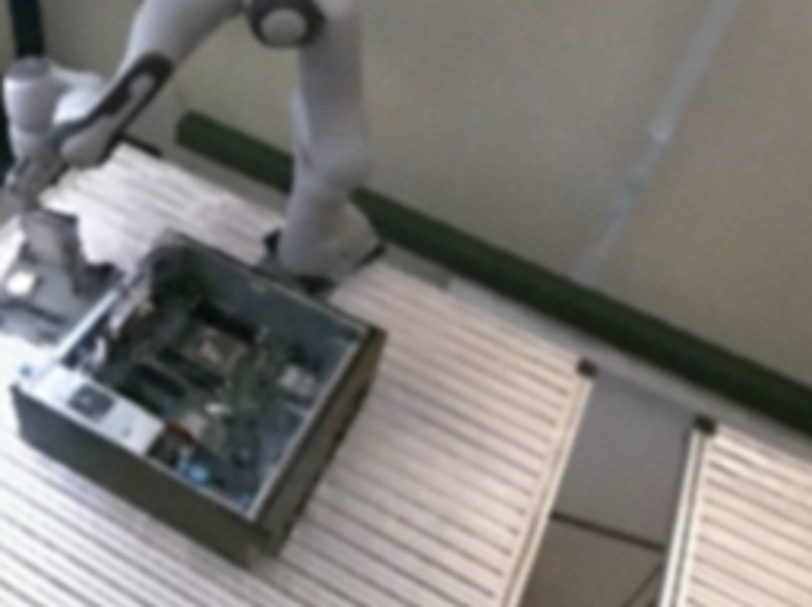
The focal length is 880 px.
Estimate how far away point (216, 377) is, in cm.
158.9
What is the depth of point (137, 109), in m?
1.38
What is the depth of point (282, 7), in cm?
128.2
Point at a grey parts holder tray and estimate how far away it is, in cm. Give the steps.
Position in the image: (45, 292)
Endpoints: (24, 337), (82, 245)
Span in the image = sqrt((82 - 24)^2 + (337 - 245)^2) = 109 px
Actual span ≈ 20.5 cm
Distance = focal length * actual span / span in the image = 880 * 20.5 / 109 = 165.5 cm
